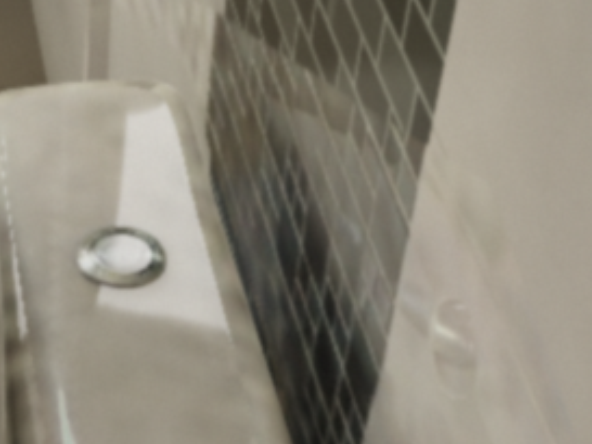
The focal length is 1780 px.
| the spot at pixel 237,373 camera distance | 1052 mm. |
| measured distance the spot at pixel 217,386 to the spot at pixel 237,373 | 16 mm. |
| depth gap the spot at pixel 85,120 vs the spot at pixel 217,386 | 175 mm. |
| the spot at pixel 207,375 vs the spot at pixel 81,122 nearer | The spot at pixel 207,375. |
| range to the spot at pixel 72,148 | 1193 mm. |
